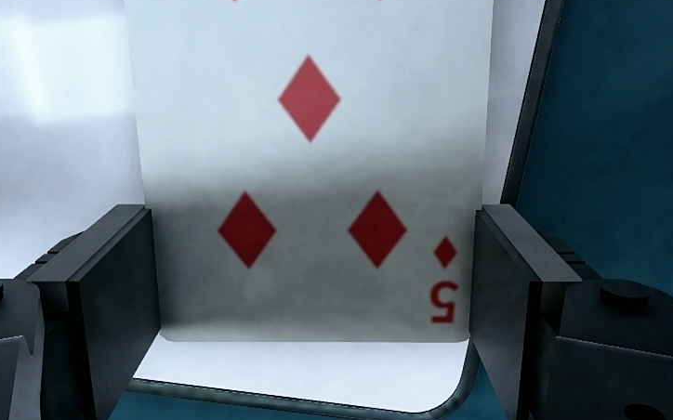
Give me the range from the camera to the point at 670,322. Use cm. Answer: 6.3
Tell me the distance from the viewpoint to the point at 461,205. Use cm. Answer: 10.4
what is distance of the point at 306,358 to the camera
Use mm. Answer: 141
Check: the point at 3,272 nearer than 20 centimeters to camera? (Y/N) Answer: Y
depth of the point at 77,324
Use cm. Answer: 7.7
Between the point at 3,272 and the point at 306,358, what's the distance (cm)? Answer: 6.8
